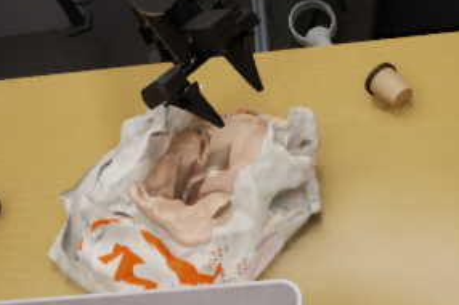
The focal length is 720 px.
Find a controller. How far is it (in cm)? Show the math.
Position in the image: (312, 39)
Opposite edges: (289, 23), (337, 23)
Size in pixels = 337 - 289 = 48 px
True size ≈ 9.6 cm
Distance from the camera = focal length * true size / size in pixels = 720 * 9.6 / 48 = 144.0 cm
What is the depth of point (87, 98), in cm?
129.4
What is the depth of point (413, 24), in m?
2.59
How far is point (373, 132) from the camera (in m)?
1.01
